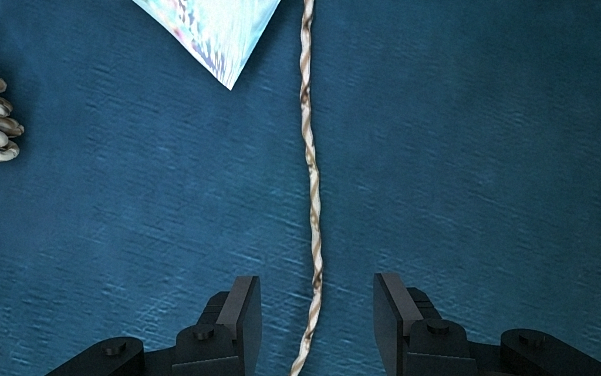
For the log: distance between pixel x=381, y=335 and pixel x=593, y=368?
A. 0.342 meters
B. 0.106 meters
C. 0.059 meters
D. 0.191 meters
C.
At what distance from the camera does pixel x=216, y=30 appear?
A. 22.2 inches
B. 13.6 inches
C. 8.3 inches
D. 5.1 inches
C.
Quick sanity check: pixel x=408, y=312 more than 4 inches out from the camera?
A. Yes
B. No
A.
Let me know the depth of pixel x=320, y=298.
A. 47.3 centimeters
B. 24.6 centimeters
B.
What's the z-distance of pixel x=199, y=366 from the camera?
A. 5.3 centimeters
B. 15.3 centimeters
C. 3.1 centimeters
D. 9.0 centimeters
D.
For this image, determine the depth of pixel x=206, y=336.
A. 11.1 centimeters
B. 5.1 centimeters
A.
